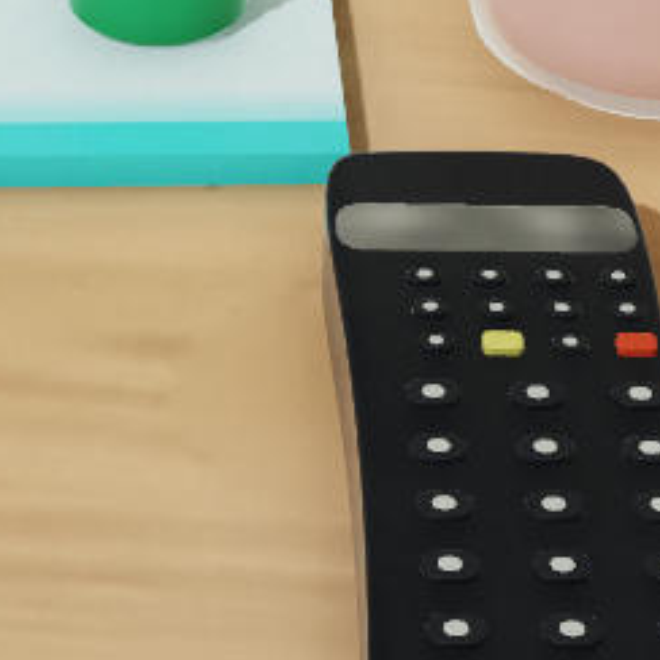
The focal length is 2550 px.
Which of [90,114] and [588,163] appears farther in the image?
[90,114]

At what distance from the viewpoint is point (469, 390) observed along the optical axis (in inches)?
13.16

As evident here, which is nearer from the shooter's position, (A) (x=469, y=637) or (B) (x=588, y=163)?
(A) (x=469, y=637)

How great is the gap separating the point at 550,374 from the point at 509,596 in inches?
1.72

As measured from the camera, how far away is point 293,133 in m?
0.402

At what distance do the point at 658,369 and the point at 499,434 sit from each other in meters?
0.027

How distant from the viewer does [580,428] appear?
1.079 feet

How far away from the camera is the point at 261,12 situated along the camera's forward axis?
17.01 inches

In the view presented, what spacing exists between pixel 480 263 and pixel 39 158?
0.078 m

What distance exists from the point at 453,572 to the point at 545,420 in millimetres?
33

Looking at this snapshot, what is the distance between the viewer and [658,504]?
0.316m

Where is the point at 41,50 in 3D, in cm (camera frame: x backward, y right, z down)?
(-41.9, -4.7, -4.6)

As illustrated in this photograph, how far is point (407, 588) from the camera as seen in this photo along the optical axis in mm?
304

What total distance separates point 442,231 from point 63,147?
0.223ft

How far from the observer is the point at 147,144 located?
1.305 feet

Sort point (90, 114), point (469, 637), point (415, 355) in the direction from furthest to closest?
point (90, 114) → point (415, 355) → point (469, 637)

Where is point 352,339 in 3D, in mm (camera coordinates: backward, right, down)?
(-342, 3, 1)

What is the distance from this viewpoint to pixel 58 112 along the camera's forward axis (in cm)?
40.4

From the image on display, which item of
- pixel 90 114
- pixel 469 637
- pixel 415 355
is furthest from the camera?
pixel 90 114

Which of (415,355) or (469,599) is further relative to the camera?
(415,355)

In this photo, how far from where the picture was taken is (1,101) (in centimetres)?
40.6

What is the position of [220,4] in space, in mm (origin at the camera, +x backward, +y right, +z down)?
(-420, -18, -54)

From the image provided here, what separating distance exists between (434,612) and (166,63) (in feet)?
0.476
